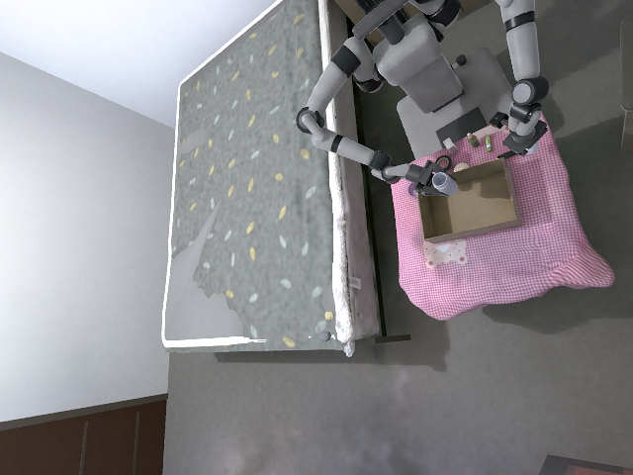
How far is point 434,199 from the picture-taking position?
52.37 inches

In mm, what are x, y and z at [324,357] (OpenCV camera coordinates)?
(49, 694, 2029)

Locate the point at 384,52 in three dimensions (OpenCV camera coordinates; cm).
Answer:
(22.3, -60.8, 115.8)

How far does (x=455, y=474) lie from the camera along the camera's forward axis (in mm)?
1508

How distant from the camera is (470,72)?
5.183ft

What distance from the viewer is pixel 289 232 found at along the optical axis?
5.430 feet

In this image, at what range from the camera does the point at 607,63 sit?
4.679 feet

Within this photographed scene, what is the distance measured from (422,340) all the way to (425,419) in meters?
0.348

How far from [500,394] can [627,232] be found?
788mm

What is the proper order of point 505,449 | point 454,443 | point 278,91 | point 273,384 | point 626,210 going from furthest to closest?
1. point 273,384
2. point 278,91
3. point 454,443
4. point 505,449
5. point 626,210

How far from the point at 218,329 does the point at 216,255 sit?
0.413 meters

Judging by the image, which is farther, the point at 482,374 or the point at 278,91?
the point at 278,91

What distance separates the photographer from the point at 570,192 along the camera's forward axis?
3.515 feet

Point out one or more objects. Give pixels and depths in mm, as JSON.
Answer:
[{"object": "white supplement bottle", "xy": [439, 179], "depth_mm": 1096}]

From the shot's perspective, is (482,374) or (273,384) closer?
(482,374)

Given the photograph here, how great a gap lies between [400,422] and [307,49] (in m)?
1.918

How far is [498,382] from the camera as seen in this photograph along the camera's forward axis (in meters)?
1.468

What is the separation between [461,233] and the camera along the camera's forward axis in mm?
1158
